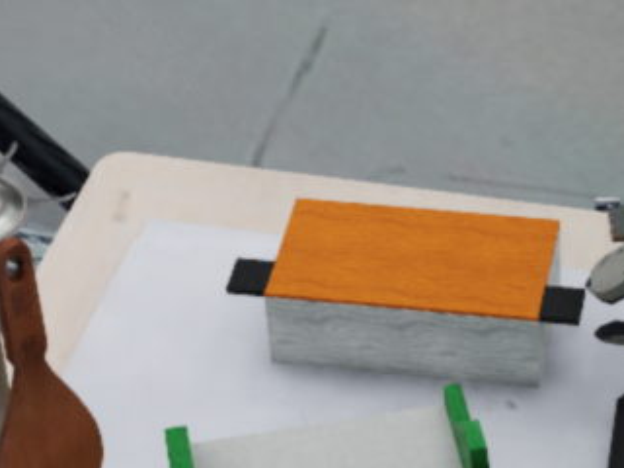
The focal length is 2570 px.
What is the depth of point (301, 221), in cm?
201.0
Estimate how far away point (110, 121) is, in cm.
332.2
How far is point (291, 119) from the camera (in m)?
3.31
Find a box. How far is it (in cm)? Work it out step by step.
Location: (340, 291)
Edge pixels: (230, 276), (583, 307)
Size in pixels = √((583 - 230)² + (307 - 276)²) = 354 px
Actual size ≈ 27.0 cm
Depth = focal length · actual size / size in pixels = 2570 · 27.0 / 354 = 196.0 cm
